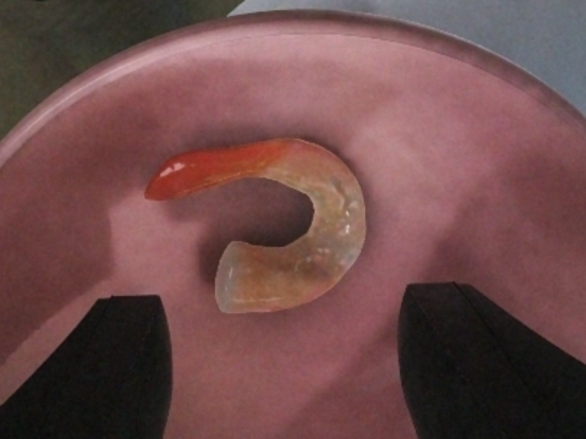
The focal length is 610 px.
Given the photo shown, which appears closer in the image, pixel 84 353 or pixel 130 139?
pixel 84 353

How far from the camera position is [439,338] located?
0.320 feet

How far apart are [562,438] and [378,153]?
8.0cm

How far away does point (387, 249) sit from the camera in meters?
0.154

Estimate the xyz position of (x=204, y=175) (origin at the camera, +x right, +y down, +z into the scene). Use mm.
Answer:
(-19, -10, 133)

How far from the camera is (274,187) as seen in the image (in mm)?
146

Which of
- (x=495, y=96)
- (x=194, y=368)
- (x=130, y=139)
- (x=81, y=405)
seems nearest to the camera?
(x=81, y=405)

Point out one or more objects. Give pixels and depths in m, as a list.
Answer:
- shrimp [338, 227]: 0.139 m

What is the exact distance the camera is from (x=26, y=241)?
12.0 cm

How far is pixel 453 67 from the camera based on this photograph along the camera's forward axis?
0.096 m

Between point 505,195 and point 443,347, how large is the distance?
0.049 meters

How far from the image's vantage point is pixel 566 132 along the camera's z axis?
9.5 cm

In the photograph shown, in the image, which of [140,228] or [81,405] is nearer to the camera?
[81,405]

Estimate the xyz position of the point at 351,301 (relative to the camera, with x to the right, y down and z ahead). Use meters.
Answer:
(0.015, 0.021, 0.160)

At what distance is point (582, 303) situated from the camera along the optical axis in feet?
0.417

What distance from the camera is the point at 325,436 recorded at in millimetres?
165

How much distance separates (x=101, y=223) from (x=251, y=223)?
36 millimetres

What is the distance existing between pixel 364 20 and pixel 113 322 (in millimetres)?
65
